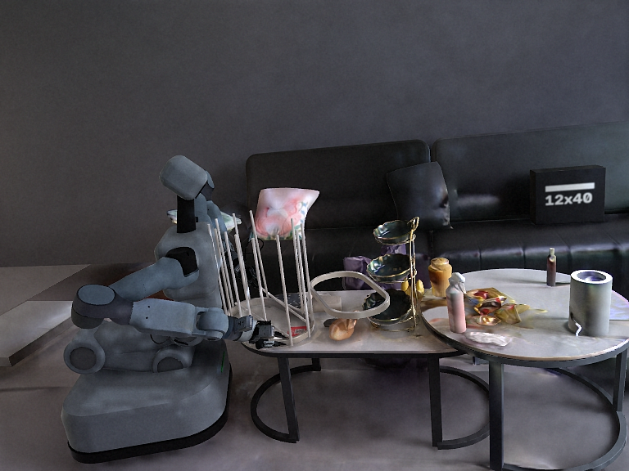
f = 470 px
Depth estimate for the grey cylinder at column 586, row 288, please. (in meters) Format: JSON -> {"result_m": 1.40}
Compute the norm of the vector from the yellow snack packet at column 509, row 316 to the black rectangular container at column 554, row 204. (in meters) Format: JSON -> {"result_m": 1.44}
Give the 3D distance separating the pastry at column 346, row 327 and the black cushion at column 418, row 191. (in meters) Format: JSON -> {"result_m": 1.49}
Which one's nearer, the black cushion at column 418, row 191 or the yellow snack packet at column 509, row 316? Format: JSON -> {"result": "yellow snack packet"}
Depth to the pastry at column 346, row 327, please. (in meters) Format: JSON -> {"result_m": 1.67}
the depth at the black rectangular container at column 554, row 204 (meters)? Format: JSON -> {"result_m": 2.72}
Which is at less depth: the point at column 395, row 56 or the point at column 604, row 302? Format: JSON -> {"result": "point at column 604, row 302"}
